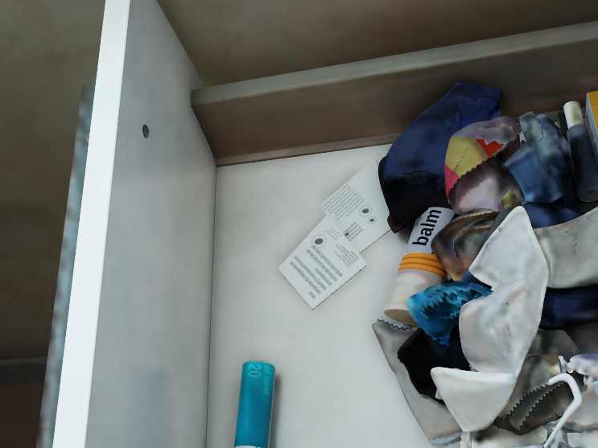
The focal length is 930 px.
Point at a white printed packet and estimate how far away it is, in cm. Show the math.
Location: (315, 277)
Opposite edges: (291, 286), (347, 239)
Size in pixels = √((347 − 291)² + (286 − 239)²) = 73 px
Actual size ≈ 5.4 cm
Distance = focal length × actual size ÷ size in pixels = 930 × 5.4 ÷ 73 = 68.8 cm
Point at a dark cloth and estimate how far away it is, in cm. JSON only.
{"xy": [418, 193], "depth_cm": 66.8}
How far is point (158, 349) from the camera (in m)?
0.588
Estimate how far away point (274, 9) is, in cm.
68.8
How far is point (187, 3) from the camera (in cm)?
68.7
